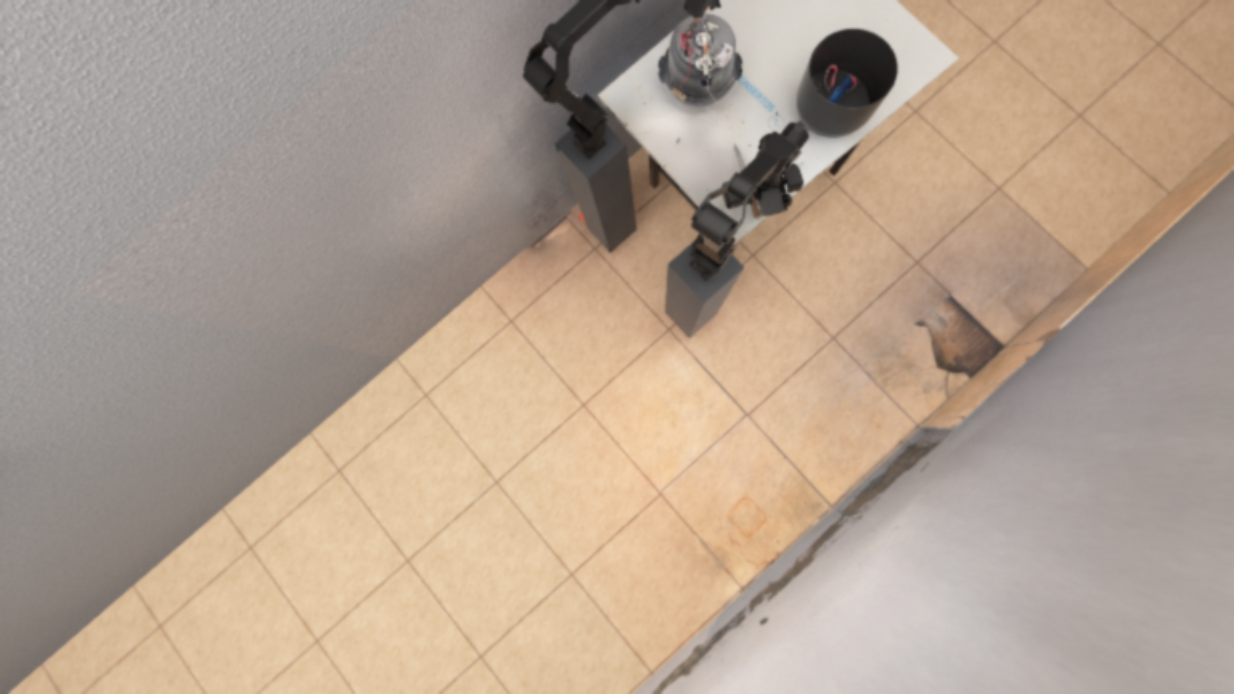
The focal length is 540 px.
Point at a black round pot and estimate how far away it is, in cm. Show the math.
Pixel: (833, 119)
Edge pixels: (809, 58), (878, 107)
Size in the image = √((878 - 809)² + (107 - 58)²) = 85 px
Physical size ≈ 21.6 cm
Depth = focal length × physical size / size in the image = 540 × 21.6 / 85 = 137.2 cm
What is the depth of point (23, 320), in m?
0.921
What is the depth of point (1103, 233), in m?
2.020
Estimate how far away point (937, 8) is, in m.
2.182
